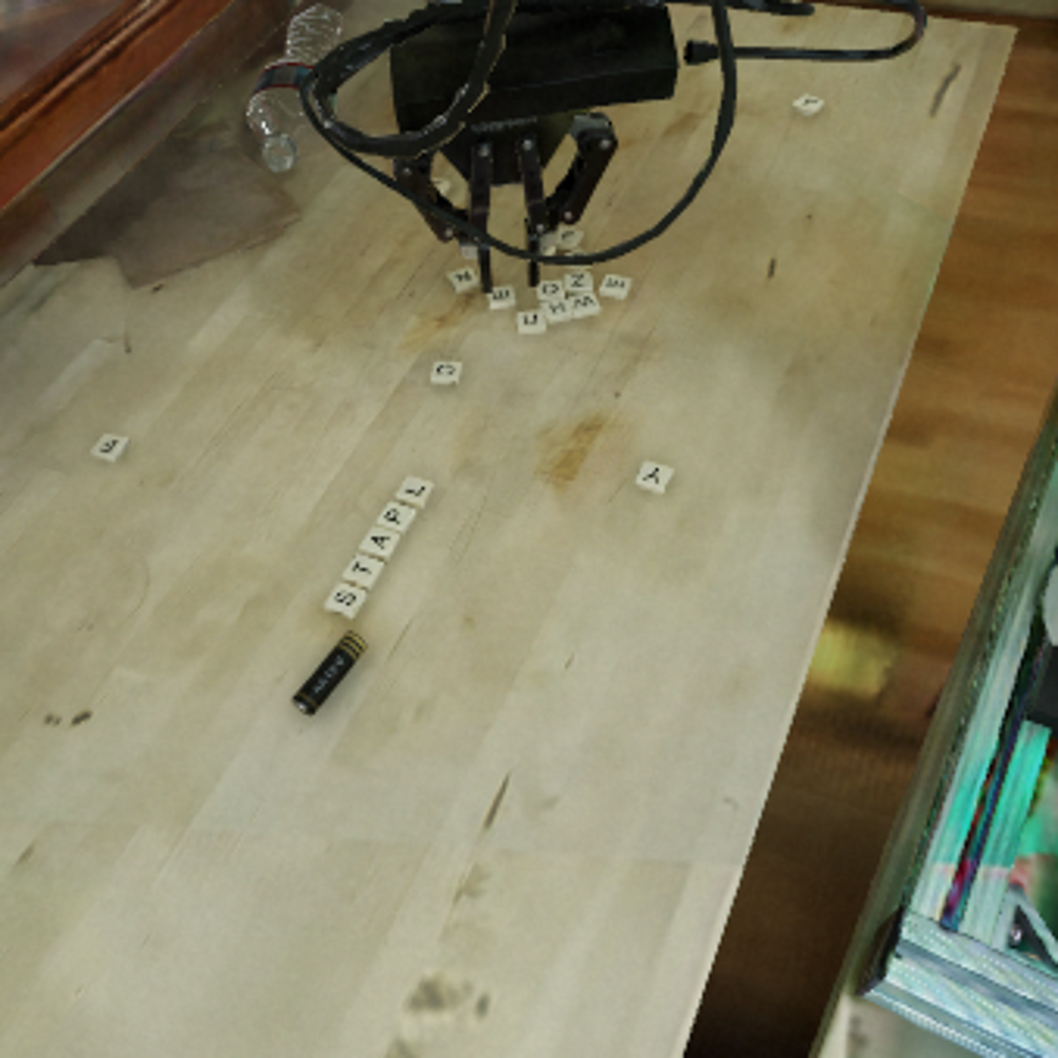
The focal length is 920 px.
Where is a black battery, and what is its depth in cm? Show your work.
Pixel: (323, 688)
Edges: (299, 710), (360, 636)
Size in pixels = sqrt((360 - 299)**2 + (710 - 636)**2) = 96 px
Real size ~ 5.2 cm
Depth = focal length * real size / size in pixels = 920 * 5.2 / 96 = 49.8 cm
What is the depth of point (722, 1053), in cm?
123.2
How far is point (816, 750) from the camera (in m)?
1.44
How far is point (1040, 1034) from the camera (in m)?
0.40
